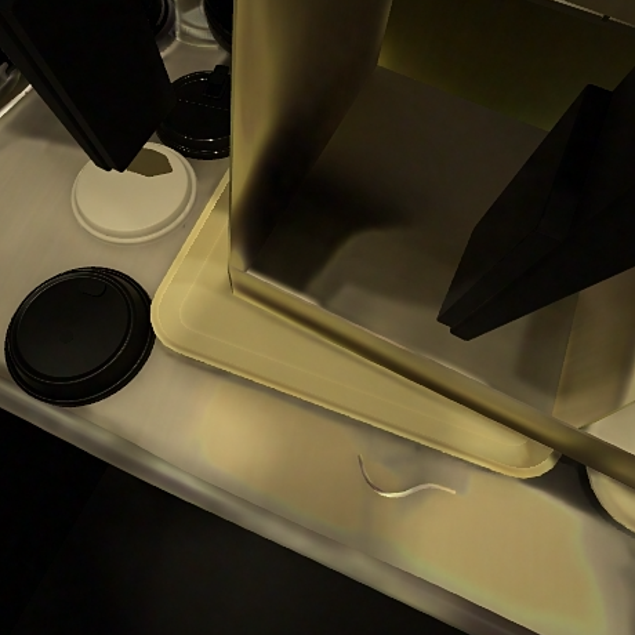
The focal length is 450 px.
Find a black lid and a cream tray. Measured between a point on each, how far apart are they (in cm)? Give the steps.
Black lid: at (100, 323), depth ≈ 27.3 cm
Cream tray: at (177, 308), depth ≈ 28.3 cm
Difference in the image plane ≈ 4.5 cm
Depth difference = 28.3 − 27.3 = 1.0 cm
Distance = √(difference in the image plane² + depth difference²) = √(4.5² + 1.0²) = 4.6 cm
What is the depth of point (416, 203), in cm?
32.5
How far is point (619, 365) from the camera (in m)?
0.22
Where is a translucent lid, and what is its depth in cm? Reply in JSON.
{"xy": [192, 33], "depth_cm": 40.4}
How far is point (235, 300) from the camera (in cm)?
28.8
